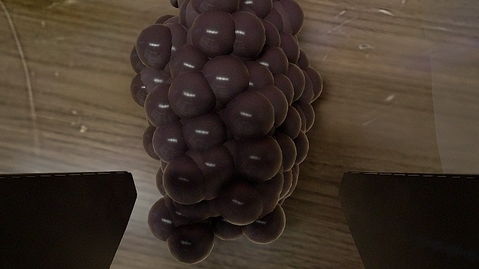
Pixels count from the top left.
1. Pixel 141,235 within 3 centimetres of the fingers' ends?
A) Yes
B) No
B
2. Is the pointing axis of your fingers within 2 centimetres of pixel 287,12?
A) Yes
B) No
B
3. How far does the hand have to reach forward to get level with pixel 287,12?
A) 5 centimetres
B) 7 centimetres
C) 3 centimetres
B
4. How far to go forward till I'm level with pixel 239,144? A rough figure will do.
2 centimetres
